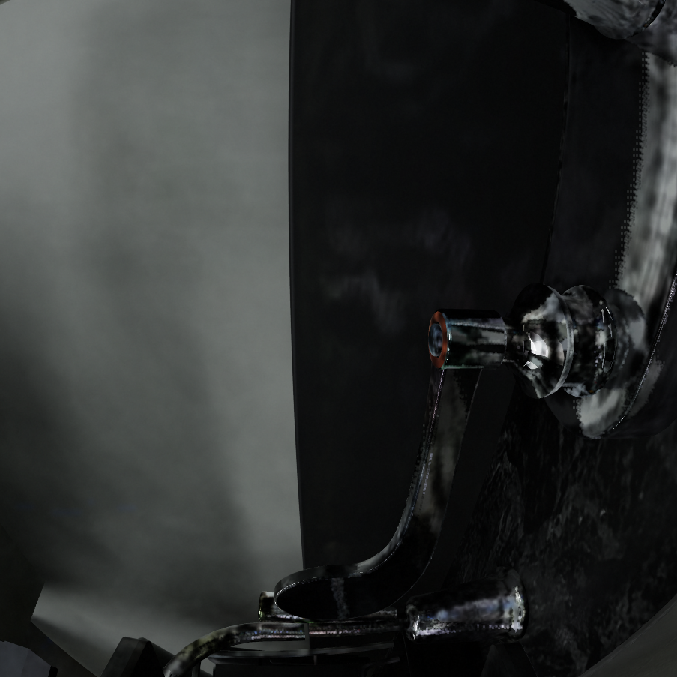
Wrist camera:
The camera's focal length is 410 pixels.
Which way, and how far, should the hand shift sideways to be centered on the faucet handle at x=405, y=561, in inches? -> 1.0 in right.
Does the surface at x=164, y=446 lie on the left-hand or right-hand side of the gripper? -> Left.
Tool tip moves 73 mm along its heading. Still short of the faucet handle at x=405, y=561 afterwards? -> No.
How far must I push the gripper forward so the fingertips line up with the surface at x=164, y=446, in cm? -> About 11.9 cm.
